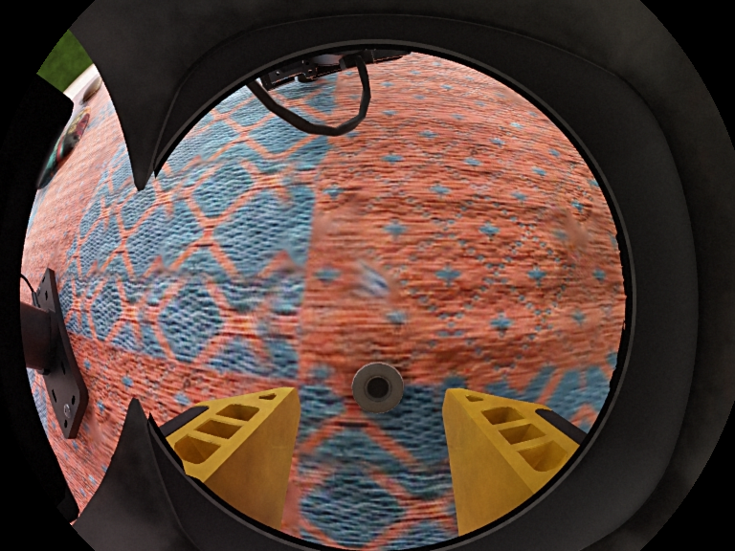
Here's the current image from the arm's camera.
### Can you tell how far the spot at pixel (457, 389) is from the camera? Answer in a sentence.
That's 3.4 inches.

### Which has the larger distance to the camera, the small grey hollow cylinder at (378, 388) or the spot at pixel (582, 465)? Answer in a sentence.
The small grey hollow cylinder at (378, 388) is deeper.

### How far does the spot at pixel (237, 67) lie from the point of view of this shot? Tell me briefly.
0.5 inches from the camera.

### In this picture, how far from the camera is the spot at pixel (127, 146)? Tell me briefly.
Depth: 0.4 inches.

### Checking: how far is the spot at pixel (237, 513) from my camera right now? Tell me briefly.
Close to 0.4 inches.

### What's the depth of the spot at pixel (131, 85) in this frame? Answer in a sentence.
It's about 0.3 inches away.

